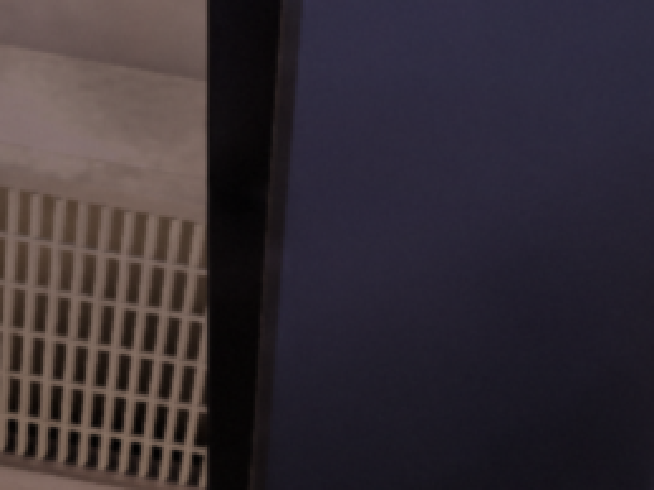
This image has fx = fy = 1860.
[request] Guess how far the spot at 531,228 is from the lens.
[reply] 0.1 m
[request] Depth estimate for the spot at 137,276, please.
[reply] 1.5 m
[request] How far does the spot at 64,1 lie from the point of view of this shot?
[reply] 1.5 m
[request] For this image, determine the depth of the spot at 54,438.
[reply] 1.7 m
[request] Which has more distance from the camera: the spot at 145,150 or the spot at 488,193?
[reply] The spot at 145,150
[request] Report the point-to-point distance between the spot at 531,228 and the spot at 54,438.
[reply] 1.6 m
